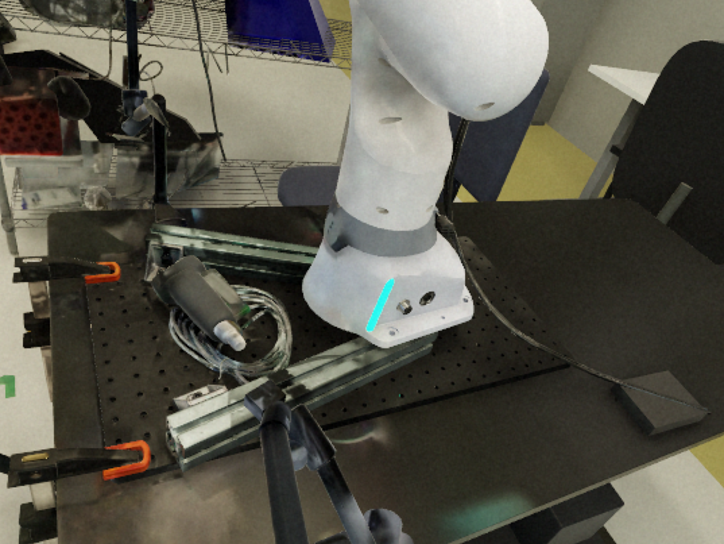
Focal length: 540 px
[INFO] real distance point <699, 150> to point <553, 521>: 108.2 cm
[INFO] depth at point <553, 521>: 109.0 cm
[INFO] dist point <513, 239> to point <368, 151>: 56.5 cm
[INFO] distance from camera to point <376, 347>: 65.5 cm
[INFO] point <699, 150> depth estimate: 146.9 cm
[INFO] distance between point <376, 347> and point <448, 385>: 10.4 cm
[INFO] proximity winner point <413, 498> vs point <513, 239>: Point <413, 498>
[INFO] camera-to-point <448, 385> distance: 67.1 cm
